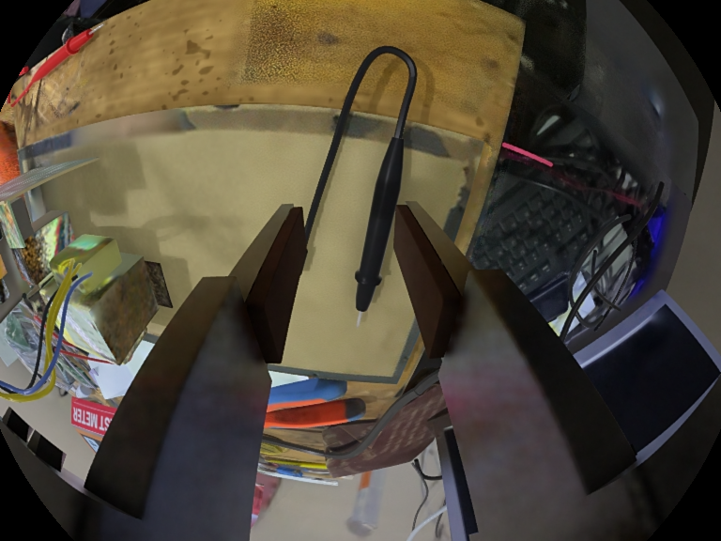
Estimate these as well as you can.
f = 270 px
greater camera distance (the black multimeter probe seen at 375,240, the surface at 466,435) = black multimeter probe seen at 375,240
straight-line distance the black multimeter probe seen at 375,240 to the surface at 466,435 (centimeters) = 9.6
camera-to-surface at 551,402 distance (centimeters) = 1.9
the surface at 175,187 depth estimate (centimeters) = 11.5
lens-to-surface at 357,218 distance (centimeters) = 12.8
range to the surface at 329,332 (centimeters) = 16.9
